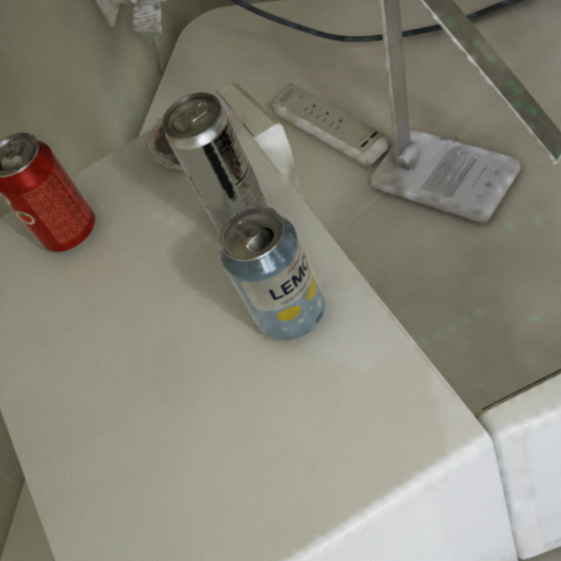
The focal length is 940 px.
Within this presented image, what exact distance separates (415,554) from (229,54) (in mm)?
1000

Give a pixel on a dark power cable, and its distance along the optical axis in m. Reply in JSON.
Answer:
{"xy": [316, 32], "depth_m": 1.435}

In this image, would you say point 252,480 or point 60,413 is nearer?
point 252,480

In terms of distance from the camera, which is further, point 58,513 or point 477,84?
point 477,84

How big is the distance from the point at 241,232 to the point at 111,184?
306 millimetres

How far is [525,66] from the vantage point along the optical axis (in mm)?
1370

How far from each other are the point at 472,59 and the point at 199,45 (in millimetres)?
688

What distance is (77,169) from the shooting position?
136.1 centimetres

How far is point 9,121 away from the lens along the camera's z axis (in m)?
1.205

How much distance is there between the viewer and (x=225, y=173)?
0.829 meters

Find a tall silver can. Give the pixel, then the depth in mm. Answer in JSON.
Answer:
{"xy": [203, 114], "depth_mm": 805}

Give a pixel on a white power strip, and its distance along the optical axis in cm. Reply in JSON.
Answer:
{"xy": [315, 111], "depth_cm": 139.4}

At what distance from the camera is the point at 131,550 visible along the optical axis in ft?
2.487

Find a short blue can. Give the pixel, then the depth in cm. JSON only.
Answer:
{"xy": [286, 306], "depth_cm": 78.5}

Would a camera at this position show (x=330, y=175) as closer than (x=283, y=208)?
No

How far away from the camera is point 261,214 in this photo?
767mm

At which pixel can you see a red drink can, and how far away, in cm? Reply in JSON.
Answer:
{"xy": [23, 178], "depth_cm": 88.7}

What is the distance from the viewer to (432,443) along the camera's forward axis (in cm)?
73.9

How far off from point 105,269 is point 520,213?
56.7 centimetres

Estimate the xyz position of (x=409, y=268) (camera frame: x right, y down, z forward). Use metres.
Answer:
(0.167, -0.015, 1.224)

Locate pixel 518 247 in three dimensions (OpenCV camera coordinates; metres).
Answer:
(0.301, -0.042, 1.195)

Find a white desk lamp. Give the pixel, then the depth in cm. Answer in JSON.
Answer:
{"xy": [455, 174], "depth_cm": 126.9}

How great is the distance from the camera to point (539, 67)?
1.360 meters
